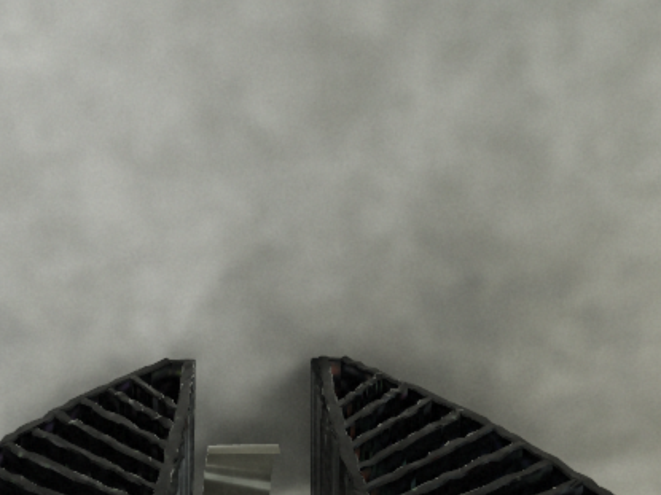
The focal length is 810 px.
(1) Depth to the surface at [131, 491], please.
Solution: 0.074 m
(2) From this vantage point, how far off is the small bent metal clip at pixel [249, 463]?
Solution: 0.106 m
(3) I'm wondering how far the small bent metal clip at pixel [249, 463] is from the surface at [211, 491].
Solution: 0.006 m
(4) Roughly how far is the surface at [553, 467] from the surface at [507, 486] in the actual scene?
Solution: 0.006 m
